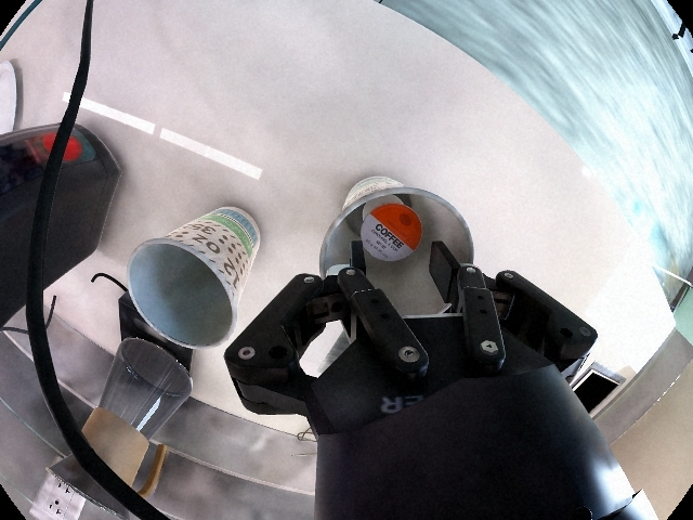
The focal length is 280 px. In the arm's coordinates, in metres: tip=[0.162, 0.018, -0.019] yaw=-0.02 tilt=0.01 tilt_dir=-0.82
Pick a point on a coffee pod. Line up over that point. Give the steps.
Coffee pod: at (386, 228)
Going straight down, the gripper lands at: (389, 234)
Offset right in the image ≈ -0.002 m
Offset up in the image ≈ 0.004 m
Image right, in the arm's axes = (cos(yaw), sin(yaw)) = (cos(-0.02), sin(-0.02)) = (1.000, -0.020)
Image up, in the arm's axes = (-sin(yaw), cos(yaw)) = (0.020, 1.000)
Move = offset right × image right + offset up × image up = -0.002 × (1.000, -0.020) + 0.004 × (0.020, 1.000) = (-0.002, 0.004) m
Target = tip + move = (0.162, 0.018) + (-0.002, 0.004) = (0.160, 0.022) m
Distance to move = √((-0.002)² + 0.004²) = 0.004 m
Lined up before the move (within 0.02 m)? 0.004 < 0.02, so yes
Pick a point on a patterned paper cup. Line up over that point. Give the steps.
Patterned paper cup: at (173, 278)
Going straight down, the gripper lands at: (389, 234)
Offset right in the image ≈ -0.177 m
Offset up in the image ≈ -0.035 m
Image right, in the arm's axes = (cos(yaw), sin(yaw)) = (cos(-0.02), sin(-0.02)) = (1.000, -0.020)
Image up, in the arm's axes = (-sin(yaw), cos(yaw)) = (0.020, 1.000)
Move = offset right × image right + offset up × image up = -0.177 × (1.000, -0.020) + (-0.035) × (0.020, 1.000) = (-0.178, -0.031) m
Target = tip + move = (0.162, 0.018) + (-0.178, -0.031) = (-0.016, -0.013) m
Distance to move = √((-0.178)² + (-0.031)²) = 0.181 m
Lined up before the move (within 0.02 m)? 0.181 ≥ 0.02, so no
